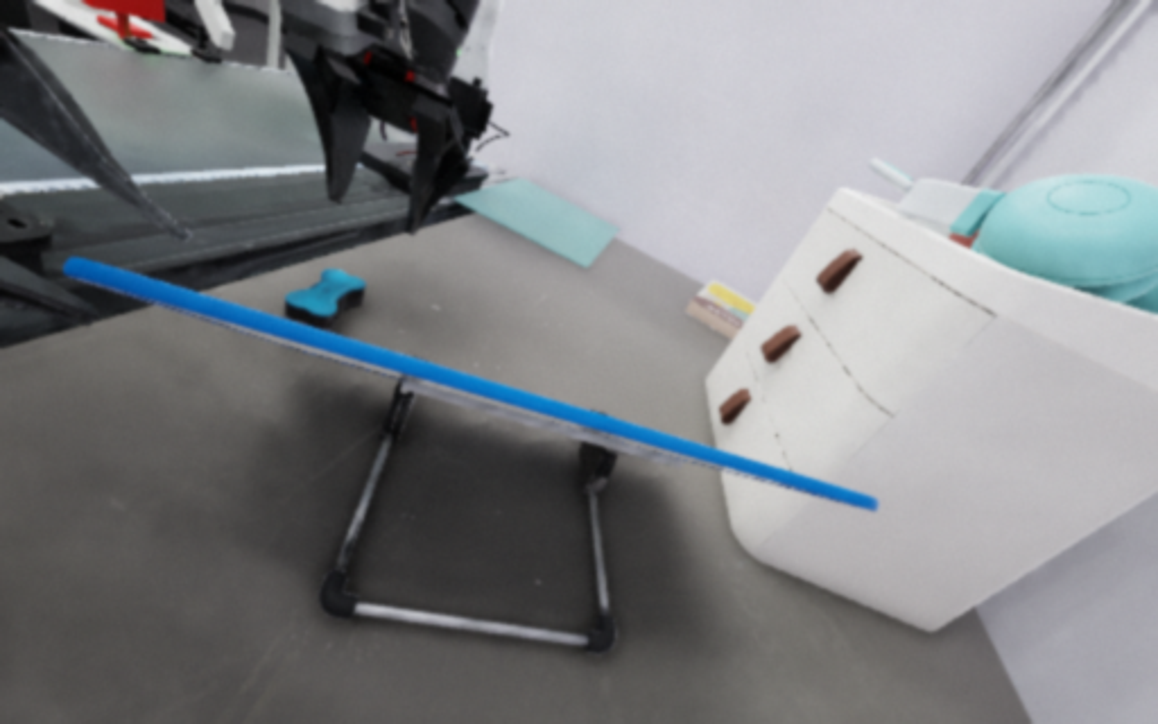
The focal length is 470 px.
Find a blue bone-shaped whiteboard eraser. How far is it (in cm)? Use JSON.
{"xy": [322, 302], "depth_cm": 37.4}
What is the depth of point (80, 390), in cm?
25.9
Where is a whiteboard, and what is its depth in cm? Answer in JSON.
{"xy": [121, 277], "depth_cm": 12.5}
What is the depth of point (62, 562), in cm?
19.8
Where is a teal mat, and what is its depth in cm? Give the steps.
Location: (573, 225)
Edge pixels: (485, 187), (603, 248)
Apparent span = sqrt((603 - 485)^2 + (248 - 187)^2) = 133 px
Physical span: about 24.1 cm
Distance = focal length * physical span / apparent span = 470 * 24.1 / 133 = 85.2 cm
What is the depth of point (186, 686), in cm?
18.3
